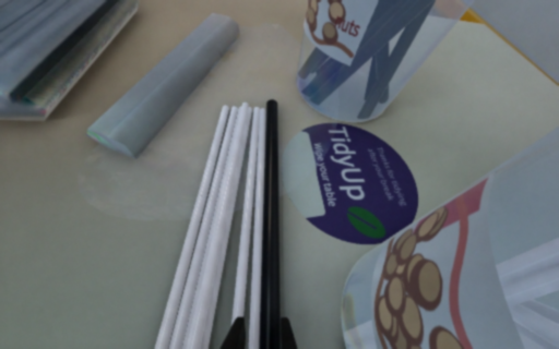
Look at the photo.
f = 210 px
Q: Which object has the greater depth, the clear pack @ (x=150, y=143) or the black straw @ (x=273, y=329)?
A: the clear pack
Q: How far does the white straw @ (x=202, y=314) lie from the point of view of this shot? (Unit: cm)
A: 10.7 centimetres
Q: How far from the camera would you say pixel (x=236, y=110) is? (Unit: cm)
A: 19.5 centimetres
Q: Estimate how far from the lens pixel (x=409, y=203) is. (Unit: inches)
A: 6.8 inches
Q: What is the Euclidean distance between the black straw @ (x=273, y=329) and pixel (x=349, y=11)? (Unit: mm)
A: 193 millimetres
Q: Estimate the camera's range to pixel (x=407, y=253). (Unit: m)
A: 0.075 metres
